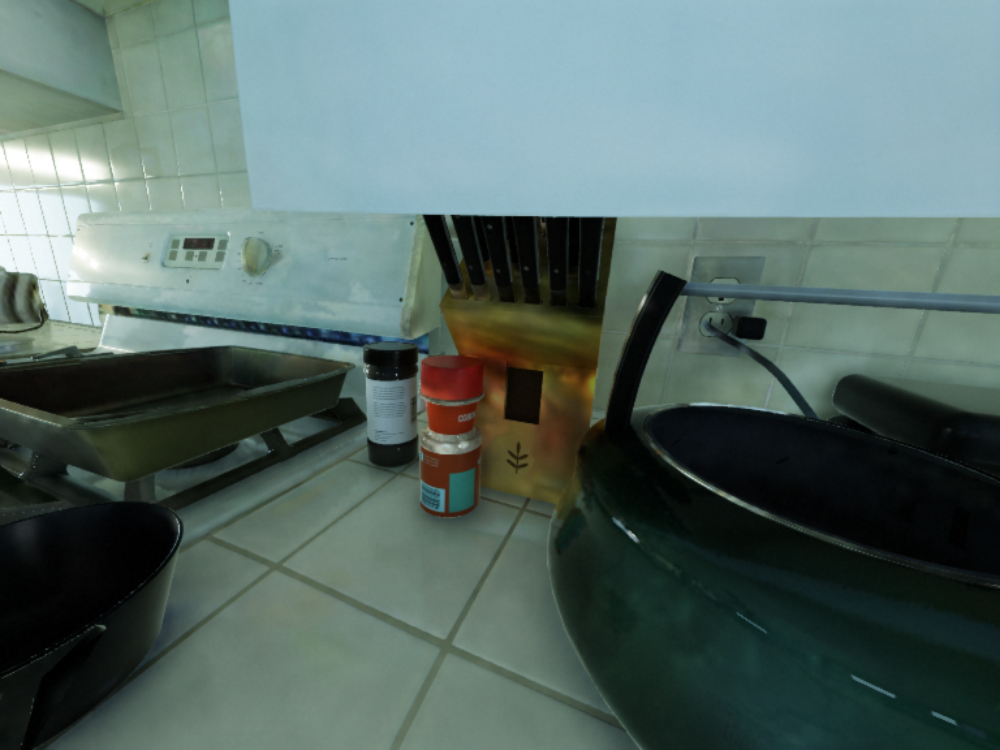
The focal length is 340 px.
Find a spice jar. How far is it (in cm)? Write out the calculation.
Pixel: (448, 444)
Opposite edges: (419, 455), (481, 455)
Span in pixels = 481 - 419 = 62 px
Actual span ≈ 4.3 cm
Depth = focal length × actual span / span in pixels = 340 × 4.3 / 62 = 23.6 cm
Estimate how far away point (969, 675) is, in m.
0.070
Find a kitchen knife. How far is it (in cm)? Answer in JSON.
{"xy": [457, 280], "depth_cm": 20.5}
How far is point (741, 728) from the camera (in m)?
0.088
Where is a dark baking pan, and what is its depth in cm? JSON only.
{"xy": [216, 409], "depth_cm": 25.1}
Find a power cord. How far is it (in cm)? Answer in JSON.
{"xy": [762, 361], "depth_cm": 35.5}
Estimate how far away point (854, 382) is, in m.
0.342
